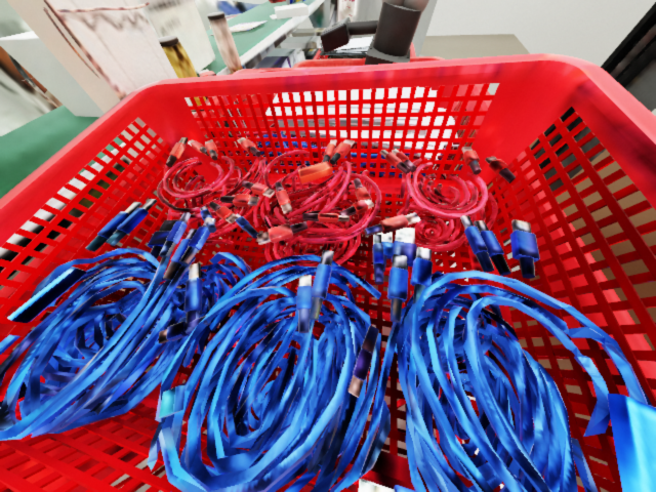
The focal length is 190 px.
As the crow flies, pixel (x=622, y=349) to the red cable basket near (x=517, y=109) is 13.1 cm.
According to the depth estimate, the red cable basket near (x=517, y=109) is 11.9 cm from the camera.
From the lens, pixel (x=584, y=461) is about 7.0 cm away.
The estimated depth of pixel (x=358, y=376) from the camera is 6.9 cm.
